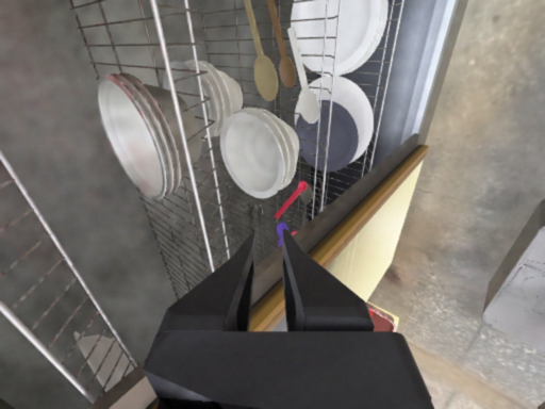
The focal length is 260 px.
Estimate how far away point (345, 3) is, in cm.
55.7
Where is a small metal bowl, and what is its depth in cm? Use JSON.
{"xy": [137, 125], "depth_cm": 35.7}
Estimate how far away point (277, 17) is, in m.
0.459
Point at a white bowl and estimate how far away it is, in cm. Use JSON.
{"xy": [240, 151], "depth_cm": 57.3}
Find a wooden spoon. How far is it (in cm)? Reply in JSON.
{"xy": [268, 81], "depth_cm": 53.5}
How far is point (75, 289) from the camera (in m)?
0.585
